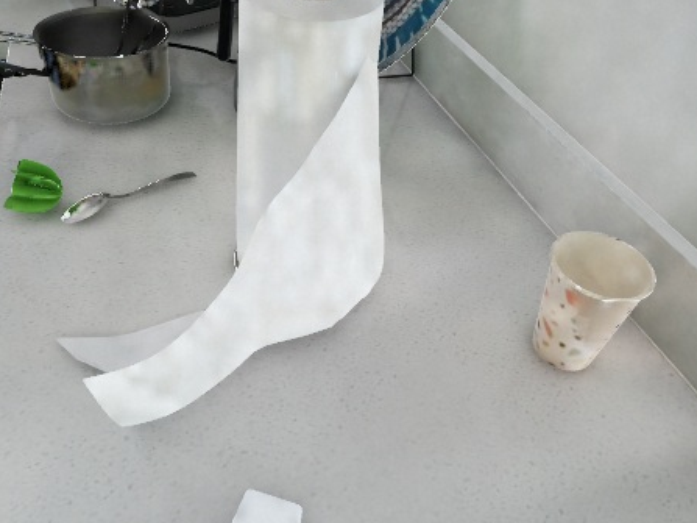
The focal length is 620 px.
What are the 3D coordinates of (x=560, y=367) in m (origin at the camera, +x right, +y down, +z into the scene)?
(0.199, 0.098, 0.590)

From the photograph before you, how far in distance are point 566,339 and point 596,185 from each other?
195mm

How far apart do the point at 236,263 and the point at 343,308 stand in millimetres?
144

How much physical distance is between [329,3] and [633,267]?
0.35m

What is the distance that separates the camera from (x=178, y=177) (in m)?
0.74

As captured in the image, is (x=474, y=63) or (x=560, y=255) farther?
(x=474, y=63)

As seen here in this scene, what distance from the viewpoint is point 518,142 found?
778 millimetres

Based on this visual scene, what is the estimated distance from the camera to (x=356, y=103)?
1.511 feet

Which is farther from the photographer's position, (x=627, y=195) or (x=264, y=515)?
(x=627, y=195)

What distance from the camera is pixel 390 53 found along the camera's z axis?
0.84 metres

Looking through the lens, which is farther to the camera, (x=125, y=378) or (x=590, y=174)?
(x=590, y=174)

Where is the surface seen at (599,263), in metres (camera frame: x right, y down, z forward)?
(0.235, 0.000, 0.580)

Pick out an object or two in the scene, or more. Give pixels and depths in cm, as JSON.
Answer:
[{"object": "silver pot", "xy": [88, 55], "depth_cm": 88.4}, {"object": "patterned paper cup", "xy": [597, 275], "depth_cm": 58.7}, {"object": "white paper towel roll", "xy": [312, 277], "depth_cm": 48.7}]

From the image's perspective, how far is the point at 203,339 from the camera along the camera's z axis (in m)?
0.38

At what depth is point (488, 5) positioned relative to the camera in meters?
0.83

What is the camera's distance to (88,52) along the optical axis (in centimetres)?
88.1

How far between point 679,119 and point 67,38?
0.78m

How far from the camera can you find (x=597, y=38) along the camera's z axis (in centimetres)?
64.9
